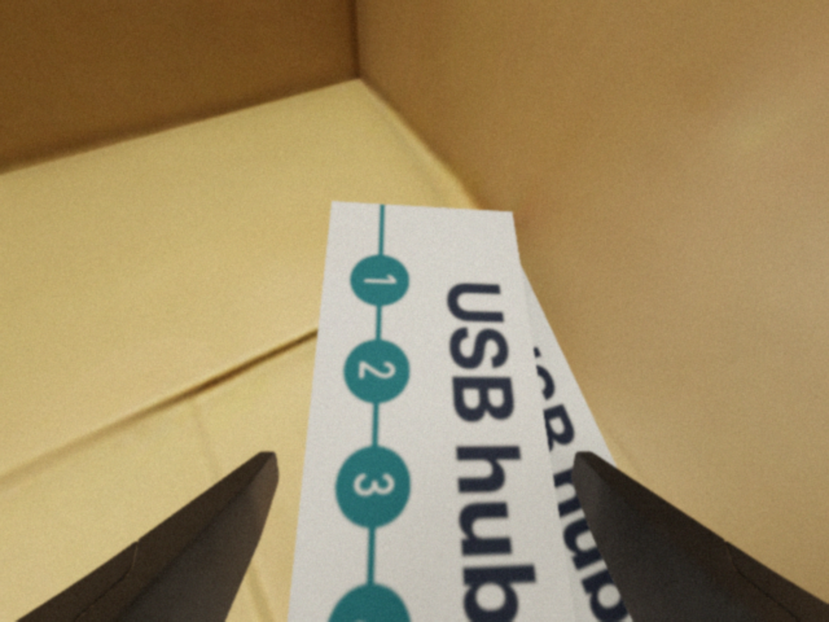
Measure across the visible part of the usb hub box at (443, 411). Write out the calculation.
Physical size ~ 6.8 cm
Edges: (309, 411), (542, 411)
Size in the image = 542 - 309 = 233 px
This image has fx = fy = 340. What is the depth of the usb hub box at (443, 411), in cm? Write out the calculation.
Distance from the camera = focal length * physical size / size in the image = 340 * 6.8 / 233 = 9.9 cm
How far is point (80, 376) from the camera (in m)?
0.14
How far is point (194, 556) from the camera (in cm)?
6.5
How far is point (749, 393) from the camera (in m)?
0.10
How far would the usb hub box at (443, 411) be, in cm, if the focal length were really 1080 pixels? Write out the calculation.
Distance from the camera = focal length * physical size / size in the image = 1080 * 6.8 / 233 = 31.5 cm
